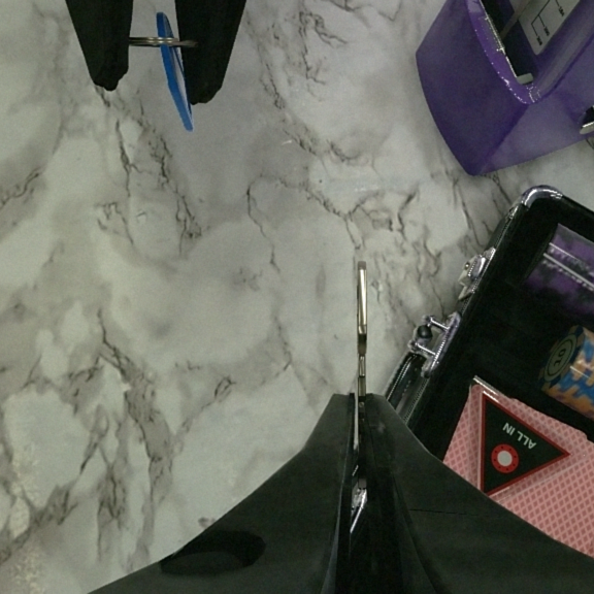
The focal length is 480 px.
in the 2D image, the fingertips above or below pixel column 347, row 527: above
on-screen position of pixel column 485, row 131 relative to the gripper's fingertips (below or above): above
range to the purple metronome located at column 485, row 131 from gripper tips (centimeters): 20
